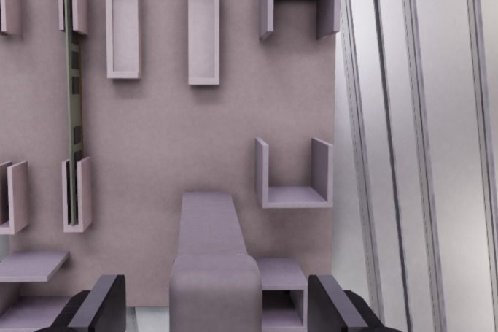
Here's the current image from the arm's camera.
I need to move sideways to line up with the green memory stick seen at (78, 141), and the move is 7.9cm left.
The surface at (76, 234) lies roughly 17.1cm from the fingertips.
The lateral offset of the surface at (137, 238) from the gripper fingertips is 4.8cm left.
Moving straight along its axis, the tool tip reaches the level of the green memory stick seen at (78, 141) after 13.2cm.
In the pointing direction, the distance still to close between the jaws and the surface at (137, 238) is 14.6cm.
In the gripper's frame, the green memory stick seen at (78, 141) sits relative to its pointing line, up or down, at 3.9cm up.
